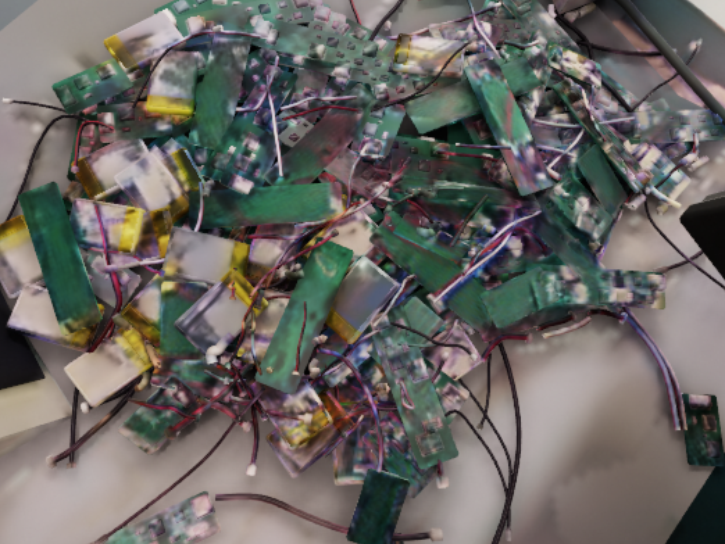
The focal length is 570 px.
Is the spot at (29,405) further away from the camera than the spot at (229,88)? Answer yes or no.
No.
Relative to the camera, is the spot at (81,274) nearer than the spot at (631,95)? Answer yes or no.
Yes.
the camera and the spot at (89,254) less than 10 cm apart? Answer yes or no.
No.
What's the camera's distance to the circuit board @ (593,131)?
About 28.2 cm.
